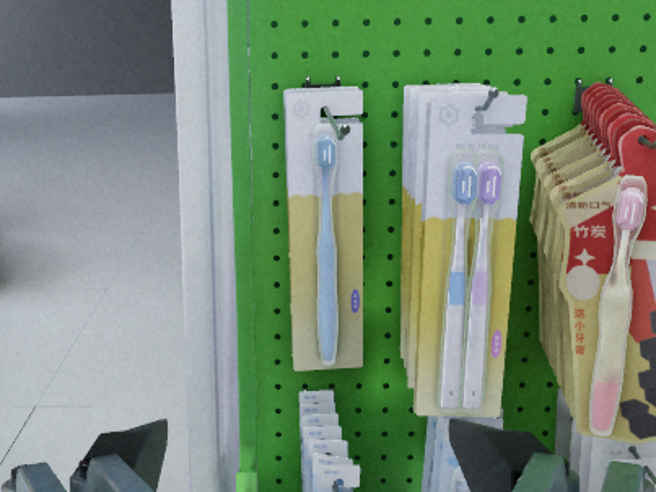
- Along the viewing direction, how far away is the spot at (494, 432)? Round it. Reply in plain English.
- The estimated depth of the spot at (494, 432) from the camera is 19 centimetres.
- How far does the spot at (269, 119) lie from the point of view of this shot? Round it. Reply in plain English.
- From where the picture was taken, the spot at (269, 119) is about 64 centimetres away.
- How far from the camera would you say the spot at (393, 365) is? Round it. Reply in plain English.
- The scene depth at the spot at (393, 365) is 72 centimetres.
